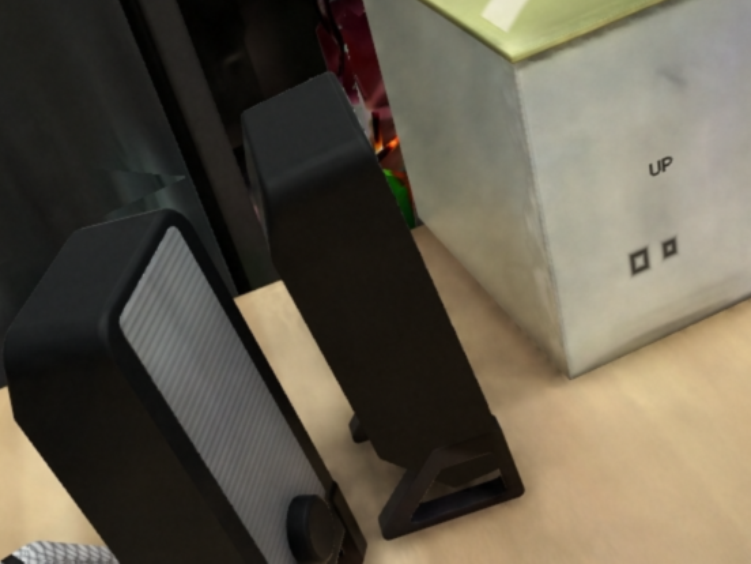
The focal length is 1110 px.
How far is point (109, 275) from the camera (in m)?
0.318
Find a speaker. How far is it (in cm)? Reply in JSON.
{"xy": [414, 353], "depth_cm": 38.5}
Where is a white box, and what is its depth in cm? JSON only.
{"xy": [587, 168], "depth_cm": 42.4}
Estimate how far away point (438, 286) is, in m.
0.554
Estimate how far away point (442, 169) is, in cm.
52.6
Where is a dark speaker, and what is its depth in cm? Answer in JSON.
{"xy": [128, 401], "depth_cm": 31.0}
